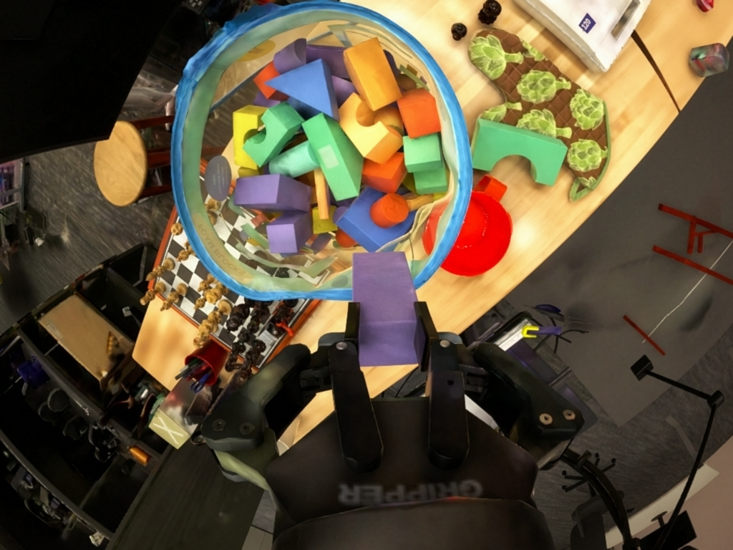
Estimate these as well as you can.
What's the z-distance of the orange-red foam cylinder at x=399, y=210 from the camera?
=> Close to 0.370 m.
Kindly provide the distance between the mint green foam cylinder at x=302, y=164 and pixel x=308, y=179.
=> Close to 0.083 m.
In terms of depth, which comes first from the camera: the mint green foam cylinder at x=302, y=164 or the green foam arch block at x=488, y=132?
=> Should be the mint green foam cylinder.
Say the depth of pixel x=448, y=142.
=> The camera is 0.256 m from pixel x=448, y=142.
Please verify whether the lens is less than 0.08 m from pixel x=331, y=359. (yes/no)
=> no
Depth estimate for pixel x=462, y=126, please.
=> 0.222 m or so.
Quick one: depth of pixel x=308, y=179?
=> Maybe 0.439 m.
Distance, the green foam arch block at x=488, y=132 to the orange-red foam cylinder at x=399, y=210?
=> About 0.208 m apart.
